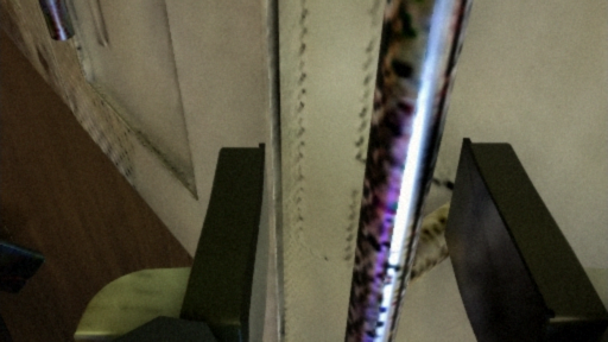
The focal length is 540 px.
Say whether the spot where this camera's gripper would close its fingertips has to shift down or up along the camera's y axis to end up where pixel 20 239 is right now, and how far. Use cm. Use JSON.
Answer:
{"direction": "down", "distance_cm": 12.0}

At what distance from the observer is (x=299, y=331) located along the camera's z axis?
243 millimetres

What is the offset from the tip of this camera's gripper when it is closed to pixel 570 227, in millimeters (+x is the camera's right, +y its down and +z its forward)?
(42, 8, 11)

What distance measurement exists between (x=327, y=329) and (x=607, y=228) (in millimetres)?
139

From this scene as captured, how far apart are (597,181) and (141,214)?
110.3 cm

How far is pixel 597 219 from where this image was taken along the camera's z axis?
9.9 centimetres

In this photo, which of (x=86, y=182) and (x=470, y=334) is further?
(x=86, y=182)

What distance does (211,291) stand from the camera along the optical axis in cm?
6.0

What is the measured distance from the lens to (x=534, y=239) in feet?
0.221

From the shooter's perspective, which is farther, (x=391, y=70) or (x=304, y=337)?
(x=304, y=337)

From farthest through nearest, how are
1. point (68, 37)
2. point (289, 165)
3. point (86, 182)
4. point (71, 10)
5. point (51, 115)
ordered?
point (86, 182) > point (51, 115) > point (71, 10) > point (68, 37) > point (289, 165)

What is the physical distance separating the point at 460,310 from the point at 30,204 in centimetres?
95.5

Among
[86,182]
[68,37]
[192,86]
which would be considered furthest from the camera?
[86,182]

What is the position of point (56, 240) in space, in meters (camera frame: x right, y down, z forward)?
(-0.469, 0.132, 1.018)

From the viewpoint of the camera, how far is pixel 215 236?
2.66 inches

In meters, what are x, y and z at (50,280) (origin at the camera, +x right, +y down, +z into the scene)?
(-0.500, 0.217, 1.060)

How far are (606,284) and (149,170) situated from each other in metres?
0.306

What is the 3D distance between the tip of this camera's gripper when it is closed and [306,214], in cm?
9.8

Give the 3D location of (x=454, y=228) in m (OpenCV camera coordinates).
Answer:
(0.026, 0.010, 0.092)

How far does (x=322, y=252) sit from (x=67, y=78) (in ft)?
1.031

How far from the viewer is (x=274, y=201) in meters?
0.211

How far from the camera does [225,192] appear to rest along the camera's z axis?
0.075m

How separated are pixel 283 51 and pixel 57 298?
1101mm

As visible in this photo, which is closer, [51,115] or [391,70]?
[391,70]

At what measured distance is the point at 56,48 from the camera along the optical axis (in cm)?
40.4

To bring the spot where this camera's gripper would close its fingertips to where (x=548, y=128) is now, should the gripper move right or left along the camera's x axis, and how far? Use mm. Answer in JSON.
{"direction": "right", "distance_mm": 35}

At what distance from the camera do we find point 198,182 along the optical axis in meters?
0.272
